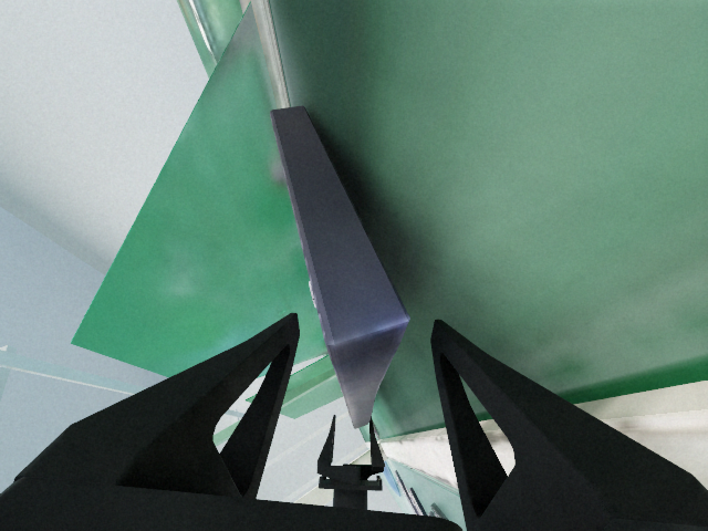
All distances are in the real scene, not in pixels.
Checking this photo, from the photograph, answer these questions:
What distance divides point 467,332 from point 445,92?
0.11 meters

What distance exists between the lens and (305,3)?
0.14 meters

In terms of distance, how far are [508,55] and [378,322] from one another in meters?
0.08

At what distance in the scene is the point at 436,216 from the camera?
4.48 inches

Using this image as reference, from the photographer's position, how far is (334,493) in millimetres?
384

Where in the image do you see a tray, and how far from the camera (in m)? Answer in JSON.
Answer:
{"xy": [357, 325], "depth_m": 0.081}

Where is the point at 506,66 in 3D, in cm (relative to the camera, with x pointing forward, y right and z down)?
(6.5, 4.1, -5.4)

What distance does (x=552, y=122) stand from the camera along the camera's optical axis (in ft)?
0.20

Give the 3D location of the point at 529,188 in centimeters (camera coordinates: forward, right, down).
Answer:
(7.2, 5.3, -2.3)

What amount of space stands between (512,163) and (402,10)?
0.07 metres

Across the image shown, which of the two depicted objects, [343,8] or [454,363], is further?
[343,8]

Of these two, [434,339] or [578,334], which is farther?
[434,339]

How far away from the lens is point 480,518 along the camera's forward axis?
0.07 metres

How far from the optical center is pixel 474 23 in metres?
0.07

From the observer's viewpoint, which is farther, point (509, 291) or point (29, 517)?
point (509, 291)

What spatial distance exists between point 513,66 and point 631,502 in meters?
0.09

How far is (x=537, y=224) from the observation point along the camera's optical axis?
0.07 metres

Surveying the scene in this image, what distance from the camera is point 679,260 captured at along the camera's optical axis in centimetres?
5.1
